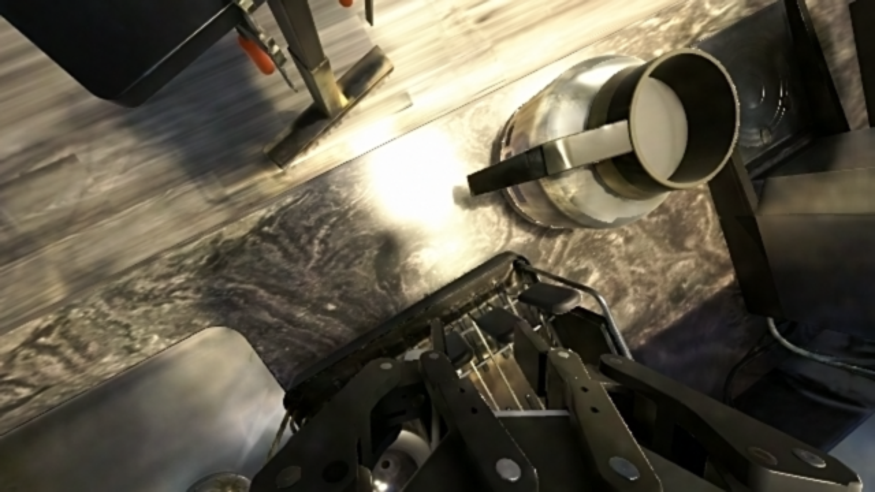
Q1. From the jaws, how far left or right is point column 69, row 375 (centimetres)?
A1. left 38.9

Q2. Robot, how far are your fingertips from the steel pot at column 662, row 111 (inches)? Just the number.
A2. 12.3

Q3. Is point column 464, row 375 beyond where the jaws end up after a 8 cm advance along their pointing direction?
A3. yep

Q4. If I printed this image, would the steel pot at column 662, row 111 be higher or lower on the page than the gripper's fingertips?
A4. higher

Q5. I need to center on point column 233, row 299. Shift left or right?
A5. left

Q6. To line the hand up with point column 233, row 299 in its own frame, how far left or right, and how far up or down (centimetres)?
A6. left 24.0, down 2.5

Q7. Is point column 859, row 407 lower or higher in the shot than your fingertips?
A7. lower

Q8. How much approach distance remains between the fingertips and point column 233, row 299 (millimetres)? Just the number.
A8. 154

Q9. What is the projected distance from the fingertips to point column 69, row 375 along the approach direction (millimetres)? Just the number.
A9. 128

